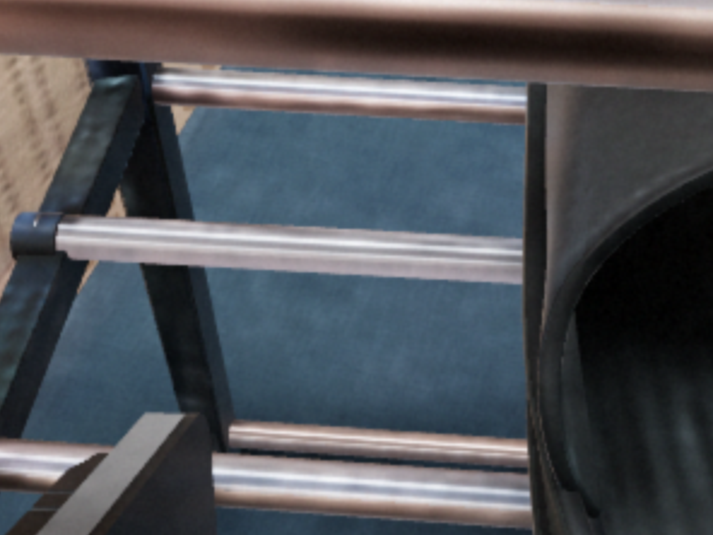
1. How much further from the lens than the spot at (629, 181) is the spot at (507, 109)?
(A) 11.9 centimeters
(B) 5.9 centimeters
(A)
2. How far away does the spot at (285, 507) sit from the point where this was shot?
(A) 47.0 centimeters
(B) 22.5 centimeters
(B)
3. Depth estimate for the spot at (124, 449), please.
(A) 7.4 centimeters
(B) 13.8 centimeters
(B)
4. what is distance of the spot at (372, 406) to the camera
(A) 46.7 centimeters
(B) 81.9 centimeters
(A)
5. Camera-to-spot at (454, 451) range?
(A) 42.6 centimeters
(B) 86.8 centimeters
(C) 21.0 centimeters
(A)
6. Guess how far the spot at (490, 22) is from the lens.
(A) 6.9 centimeters
(B) 13.5 centimeters
(A)
7. Estimate the real-world distance between the spot at (454, 451) and the spot at (629, 181).
(A) 36.1 centimeters
(B) 25.5 centimeters
(B)
8. Could you work out the distance between the spot at (285, 507) and the spot at (124, 449)?
(A) 9.1 centimeters
(B) 16.5 centimeters
(A)
